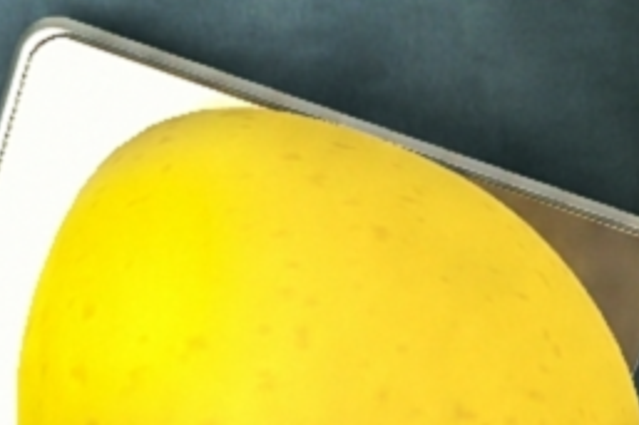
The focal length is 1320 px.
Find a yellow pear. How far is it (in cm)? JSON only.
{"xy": [446, 388], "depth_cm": 13.1}
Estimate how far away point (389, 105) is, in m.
0.208
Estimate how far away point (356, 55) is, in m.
0.206
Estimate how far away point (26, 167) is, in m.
0.191
